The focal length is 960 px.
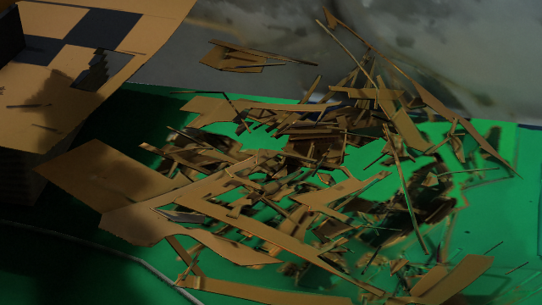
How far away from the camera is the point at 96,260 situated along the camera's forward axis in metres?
1.135

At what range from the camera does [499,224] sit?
118.4cm

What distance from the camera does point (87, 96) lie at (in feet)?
3.682

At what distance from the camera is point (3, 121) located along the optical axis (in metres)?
1.085

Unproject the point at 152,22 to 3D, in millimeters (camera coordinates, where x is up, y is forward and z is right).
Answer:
(170, 1250, -155)

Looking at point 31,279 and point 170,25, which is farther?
point 170,25

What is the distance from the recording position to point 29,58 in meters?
1.186

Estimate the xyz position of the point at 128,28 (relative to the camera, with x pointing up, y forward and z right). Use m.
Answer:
(0.161, 1.240, -0.185)

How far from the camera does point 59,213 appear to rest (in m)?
1.203

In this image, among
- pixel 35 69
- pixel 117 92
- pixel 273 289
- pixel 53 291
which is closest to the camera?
pixel 273 289

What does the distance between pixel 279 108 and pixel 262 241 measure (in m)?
0.179

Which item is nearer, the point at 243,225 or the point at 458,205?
the point at 243,225

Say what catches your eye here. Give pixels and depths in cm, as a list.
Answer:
- cable (127, 257): 113.2 cm
- cardboard offcut (279, 238): 103.2 cm

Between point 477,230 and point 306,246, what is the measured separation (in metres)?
0.263

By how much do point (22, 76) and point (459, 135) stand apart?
1.946 ft

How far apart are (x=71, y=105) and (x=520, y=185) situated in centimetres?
57.9

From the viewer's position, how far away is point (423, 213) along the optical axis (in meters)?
1.200

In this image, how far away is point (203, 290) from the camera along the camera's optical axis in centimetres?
100.0
